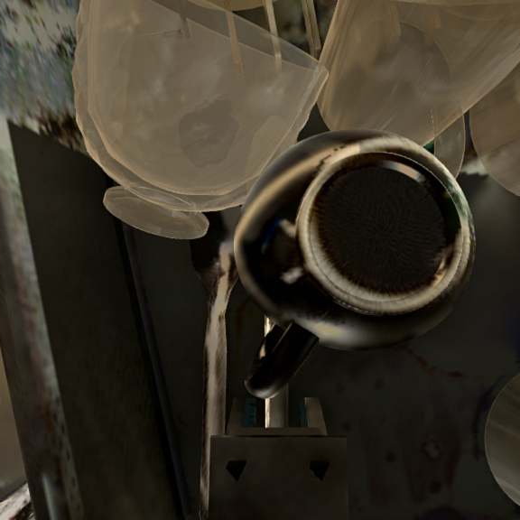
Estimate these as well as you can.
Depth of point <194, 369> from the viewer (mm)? about 188 mm
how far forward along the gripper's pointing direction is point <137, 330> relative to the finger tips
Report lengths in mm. about 11 mm
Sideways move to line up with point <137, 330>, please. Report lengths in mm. 59 mm left
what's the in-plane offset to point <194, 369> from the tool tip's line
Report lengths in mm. 36 mm left, then 18 mm up
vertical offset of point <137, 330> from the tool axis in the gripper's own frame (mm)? 37 mm up
